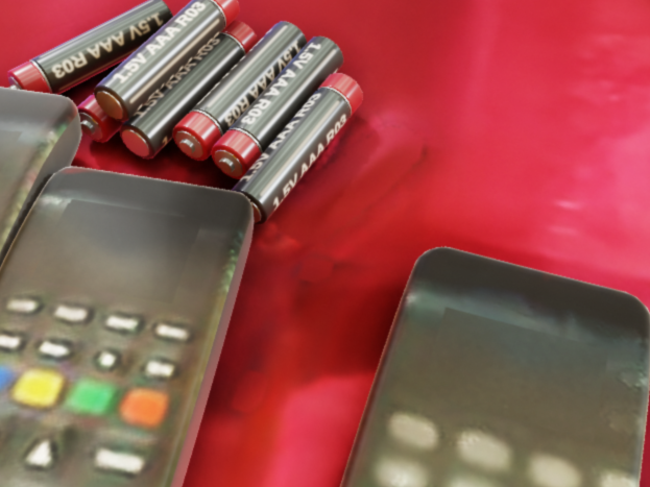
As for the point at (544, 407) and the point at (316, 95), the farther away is the point at (316, 95).
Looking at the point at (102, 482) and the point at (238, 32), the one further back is the point at (238, 32).
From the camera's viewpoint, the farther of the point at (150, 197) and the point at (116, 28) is the point at (116, 28).
